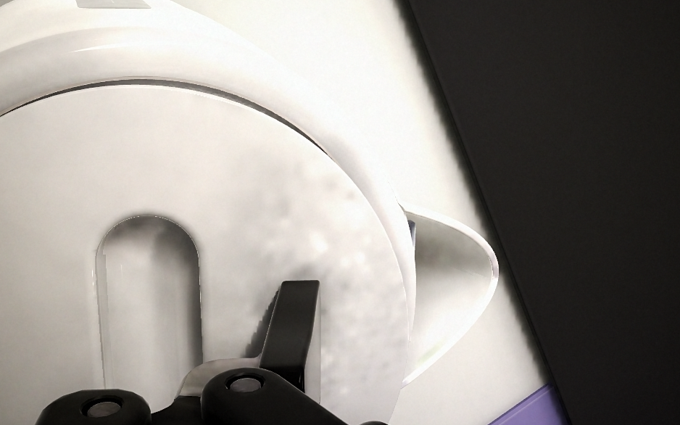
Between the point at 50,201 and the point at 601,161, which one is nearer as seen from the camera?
the point at 50,201

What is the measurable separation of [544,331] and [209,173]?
277 mm

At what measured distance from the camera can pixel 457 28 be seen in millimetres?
330

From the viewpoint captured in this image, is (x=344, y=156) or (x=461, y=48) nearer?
(x=344, y=156)

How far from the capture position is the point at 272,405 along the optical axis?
0.350ft

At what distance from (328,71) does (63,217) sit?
0.198 meters

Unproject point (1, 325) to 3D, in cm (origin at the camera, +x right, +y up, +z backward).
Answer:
(-6.2, -2.1, -14.8)

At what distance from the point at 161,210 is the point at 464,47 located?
0.710 ft

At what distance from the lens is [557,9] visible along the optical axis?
1.124 ft

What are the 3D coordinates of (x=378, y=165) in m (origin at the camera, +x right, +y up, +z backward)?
(0.008, 0.010, -0.173)

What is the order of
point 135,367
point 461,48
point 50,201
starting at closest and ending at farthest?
point 50,201, point 135,367, point 461,48

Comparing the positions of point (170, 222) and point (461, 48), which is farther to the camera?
point (461, 48)

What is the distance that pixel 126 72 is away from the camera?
0.151 meters

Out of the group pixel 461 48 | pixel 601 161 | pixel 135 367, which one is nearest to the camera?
pixel 135 367

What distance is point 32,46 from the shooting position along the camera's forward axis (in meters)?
0.146

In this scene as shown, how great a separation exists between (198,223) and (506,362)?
283 mm

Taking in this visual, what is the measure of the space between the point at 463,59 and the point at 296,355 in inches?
9.24

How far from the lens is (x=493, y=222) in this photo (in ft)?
1.188

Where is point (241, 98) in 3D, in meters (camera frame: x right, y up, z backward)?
(-0.020, 0.022, -0.160)

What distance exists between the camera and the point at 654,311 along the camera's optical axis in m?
0.407

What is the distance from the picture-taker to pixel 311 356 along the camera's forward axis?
0.435 feet

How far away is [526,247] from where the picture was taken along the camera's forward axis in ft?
1.218

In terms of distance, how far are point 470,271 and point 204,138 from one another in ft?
0.287
